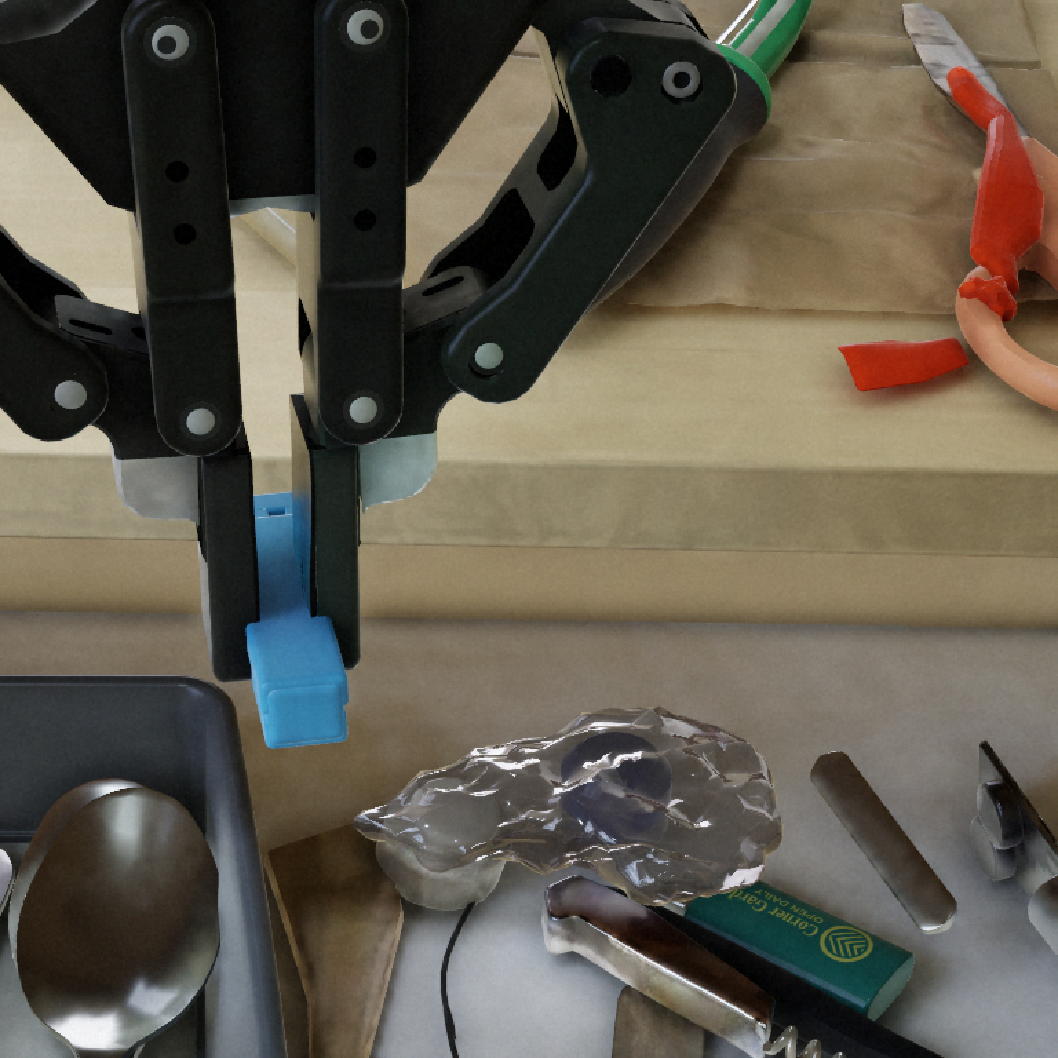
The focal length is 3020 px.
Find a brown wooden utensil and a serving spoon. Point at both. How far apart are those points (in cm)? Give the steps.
Brown wooden utensil: pixel (339, 897), depth ≈ 77.4 cm
Serving spoon: pixel (156, 897), depth ≈ 74.7 cm
Offset in the image plane ≈ 4.5 cm
Depth offset = 77.4 − 74.7 = 2.7 cm
Distance = √(offset in the image plane² + depth offset²) = √(4.5² + 2.7²) = 5.2 cm
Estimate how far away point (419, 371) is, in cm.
42.8
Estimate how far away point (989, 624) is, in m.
0.892
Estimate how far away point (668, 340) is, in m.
0.650
